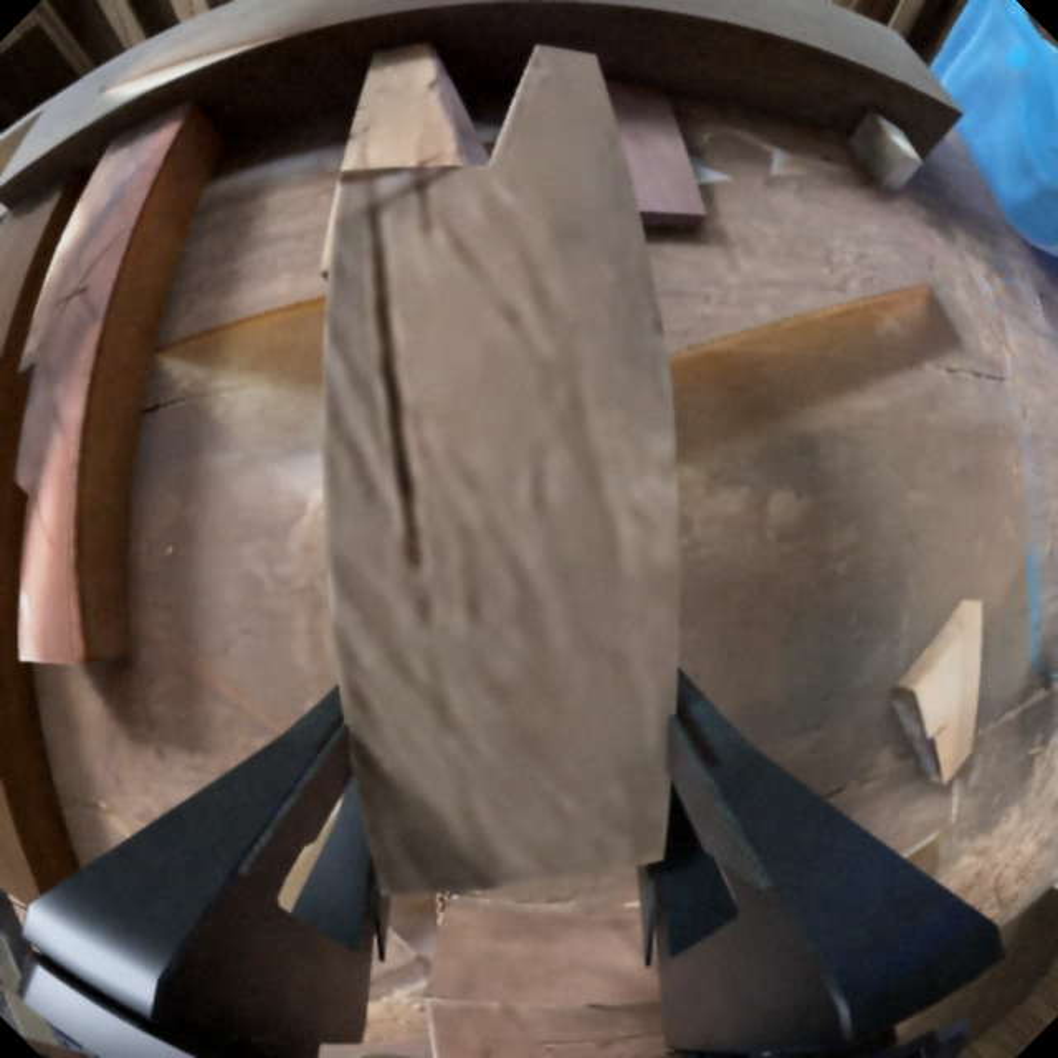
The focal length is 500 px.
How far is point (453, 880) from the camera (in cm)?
6.4
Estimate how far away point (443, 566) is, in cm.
7.1
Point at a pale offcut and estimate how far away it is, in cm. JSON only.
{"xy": [943, 749], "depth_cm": 15.4}
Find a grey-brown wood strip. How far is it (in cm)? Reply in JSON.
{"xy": [511, 390], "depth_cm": 7.5}
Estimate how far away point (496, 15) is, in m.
0.15
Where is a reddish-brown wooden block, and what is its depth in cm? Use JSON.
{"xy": [71, 582], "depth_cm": 13.3}
